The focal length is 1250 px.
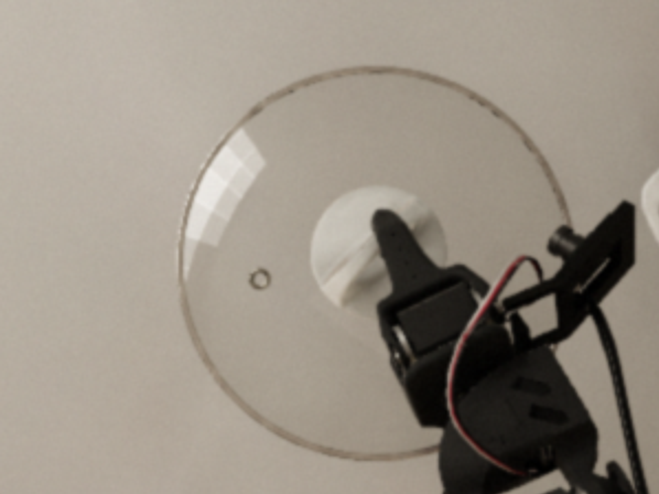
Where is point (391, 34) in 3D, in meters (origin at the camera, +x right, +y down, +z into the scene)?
(0.038, -0.130, 0.760)

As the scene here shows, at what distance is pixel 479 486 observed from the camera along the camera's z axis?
18.59 inches

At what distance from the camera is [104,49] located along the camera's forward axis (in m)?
0.763

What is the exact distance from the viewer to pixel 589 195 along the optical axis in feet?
2.431

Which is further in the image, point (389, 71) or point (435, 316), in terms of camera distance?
point (389, 71)

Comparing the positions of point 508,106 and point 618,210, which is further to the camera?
point 508,106

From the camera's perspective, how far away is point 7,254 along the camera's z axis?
2.447 feet

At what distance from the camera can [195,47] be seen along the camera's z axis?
762 mm

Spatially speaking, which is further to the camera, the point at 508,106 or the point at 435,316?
the point at 508,106

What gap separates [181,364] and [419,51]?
23.6 centimetres

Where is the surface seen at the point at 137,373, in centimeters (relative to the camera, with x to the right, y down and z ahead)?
(-11.1, 7.4, 73.3)

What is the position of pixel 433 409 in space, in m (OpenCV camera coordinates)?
(0.042, 0.066, 0.509)

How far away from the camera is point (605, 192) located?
741mm

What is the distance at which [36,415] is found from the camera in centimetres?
73.1

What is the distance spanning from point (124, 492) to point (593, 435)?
0.338 m

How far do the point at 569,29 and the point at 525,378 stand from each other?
13.17 inches

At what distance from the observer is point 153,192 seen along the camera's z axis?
74.9cm

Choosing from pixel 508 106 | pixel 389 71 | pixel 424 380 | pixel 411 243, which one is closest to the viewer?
pixel 424 380

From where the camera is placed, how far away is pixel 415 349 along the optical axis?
1.612 ft

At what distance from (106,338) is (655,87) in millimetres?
361

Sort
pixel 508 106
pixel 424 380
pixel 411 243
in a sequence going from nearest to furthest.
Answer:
1. pixel 424 380
2. pixel 411 243
3. pixel 508 106

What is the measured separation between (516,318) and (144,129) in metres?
0.334

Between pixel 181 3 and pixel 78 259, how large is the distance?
16.7 centimetres
